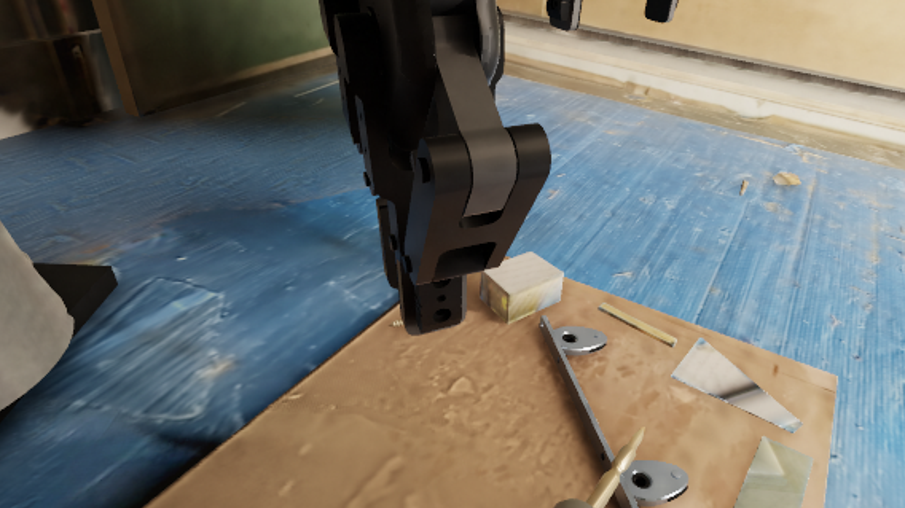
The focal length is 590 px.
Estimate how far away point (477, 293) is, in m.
0.367
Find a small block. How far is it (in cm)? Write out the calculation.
Location: (512, 285)
Edge pixels: (484, 302), (558, 269)
Span in pixels = √((558 - 484)² + (302 - 269)²) = 81 px
Real span ≈ 4.9 cm
Depth = focal length · real span / span in pixels = 590 · 4.9 / 81 = 35.7 cm
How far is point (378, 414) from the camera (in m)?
0.281
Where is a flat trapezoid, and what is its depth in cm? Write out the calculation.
Location: (703, 373)
Edge pixels: (685, 356), (780, 428)
Span in pixels = √((780 - 685)² + (428 - 356)²) = 119 px
Real span ≈ 6.1 cm
Depth = focal length · real span / span in pixels = 590 · 6.1 / 119 = 30.2 cm
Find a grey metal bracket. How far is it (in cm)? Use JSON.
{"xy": [585, 336], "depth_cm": 33.3}
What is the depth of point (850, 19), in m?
0.730
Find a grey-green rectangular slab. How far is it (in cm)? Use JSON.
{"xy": [770, 499], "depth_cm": 25.9}
